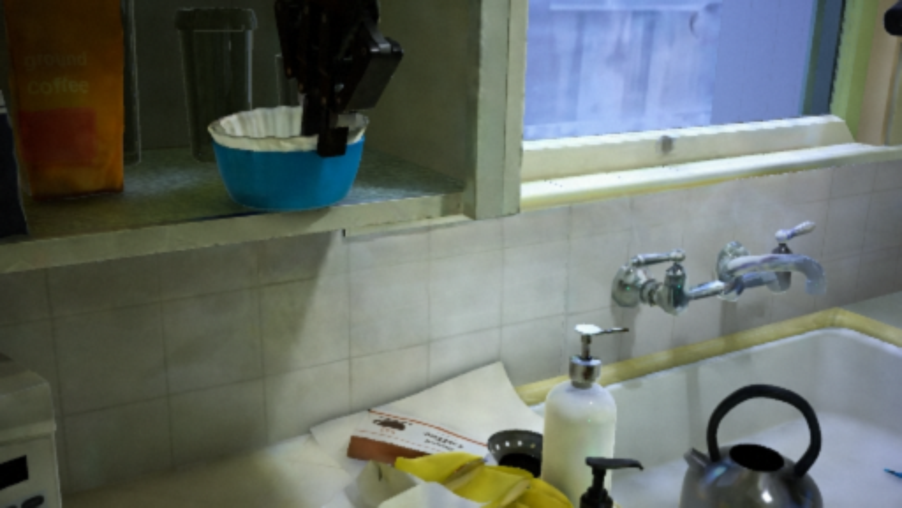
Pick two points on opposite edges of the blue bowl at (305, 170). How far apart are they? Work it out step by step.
Actual size ~ 10.4 cm
Edge pixels: (220, 175), (355, 173)
Size in the image = sqrt((355 - 220)**2 + (175 - 173)**2) = 135 px
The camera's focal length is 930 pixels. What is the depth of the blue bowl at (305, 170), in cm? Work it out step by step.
Depth = focal length * actual size / size in the image = 930 * 10.4 / 135 = 71.6 cm
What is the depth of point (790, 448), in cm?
149.8
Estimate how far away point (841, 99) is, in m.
1.60
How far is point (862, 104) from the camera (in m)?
1.61
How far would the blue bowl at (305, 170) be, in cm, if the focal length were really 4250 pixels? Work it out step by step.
Depth = focal length * actual size / size in the image = 4250 * 10.4 / 135 = 327.4 cm
